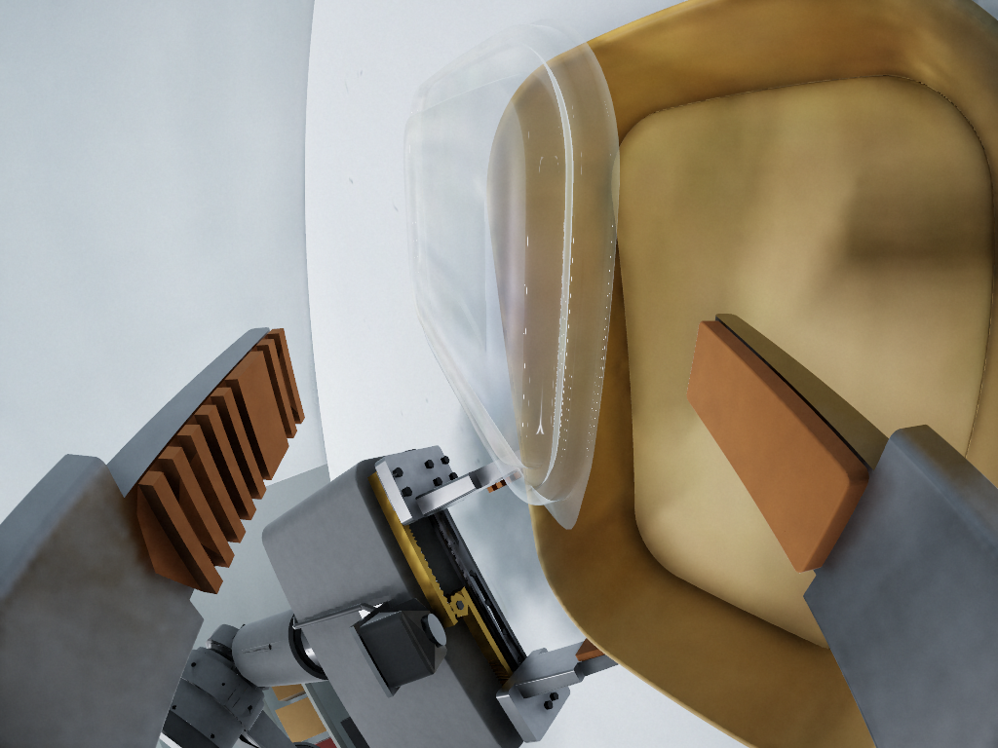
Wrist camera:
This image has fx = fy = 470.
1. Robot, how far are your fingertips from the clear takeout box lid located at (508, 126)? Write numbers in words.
forty-seven millimetres
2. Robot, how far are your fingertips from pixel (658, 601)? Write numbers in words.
one hundred seventeen millimetres
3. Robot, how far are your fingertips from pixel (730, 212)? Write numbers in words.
seventy millimetres
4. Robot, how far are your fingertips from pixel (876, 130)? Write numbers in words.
eighty-seven millimetres
